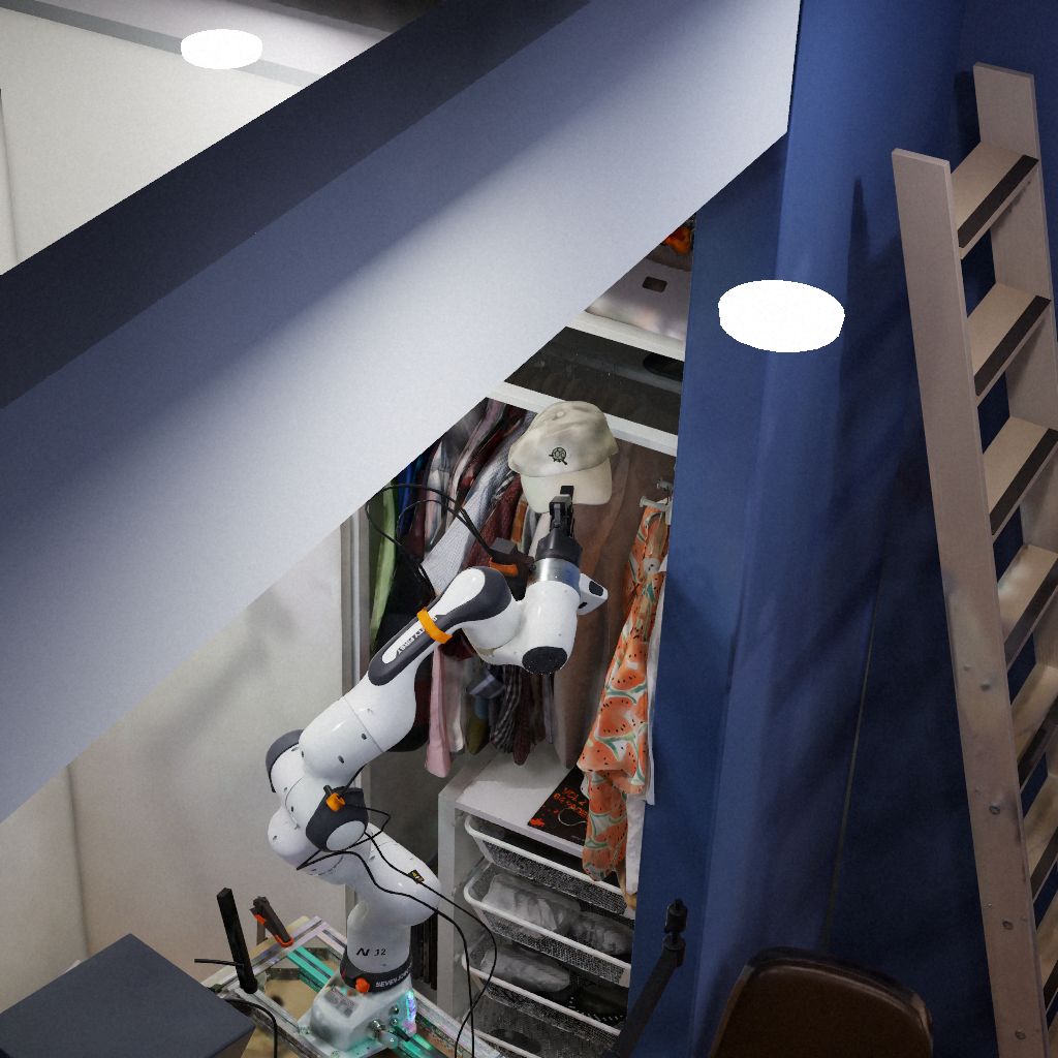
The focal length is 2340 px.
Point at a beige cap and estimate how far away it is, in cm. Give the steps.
Location: (547, 464)
Endpoints: (508, 463), (618, 447)
Size in the image = √((618 − 508)² + (463 − 447)²) = 111 px
Physical size ≈ 18.9 cm
Distance = focal length × physical size / size in the image = 2340 × 18.9 / 111 = 398.4 cm
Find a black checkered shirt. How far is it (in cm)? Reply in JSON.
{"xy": [507, 720], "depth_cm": 463.0}
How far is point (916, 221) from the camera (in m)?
3.667
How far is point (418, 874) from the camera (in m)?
3.966
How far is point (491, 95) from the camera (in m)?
2.541
